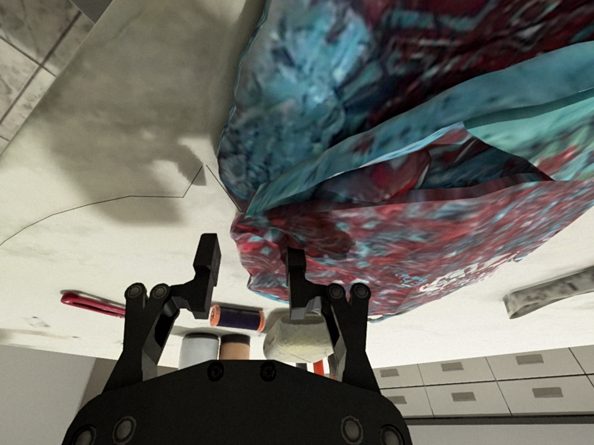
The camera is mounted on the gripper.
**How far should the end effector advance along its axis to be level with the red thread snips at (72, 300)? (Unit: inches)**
1.7 in

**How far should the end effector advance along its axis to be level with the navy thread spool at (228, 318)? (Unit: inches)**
1.7 in

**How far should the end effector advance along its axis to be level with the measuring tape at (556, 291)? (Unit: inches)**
1.8 in

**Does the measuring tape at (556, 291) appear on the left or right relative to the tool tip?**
Right

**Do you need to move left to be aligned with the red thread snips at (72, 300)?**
Yes

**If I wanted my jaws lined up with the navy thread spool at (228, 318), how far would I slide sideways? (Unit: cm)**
Left by 3.5 cm

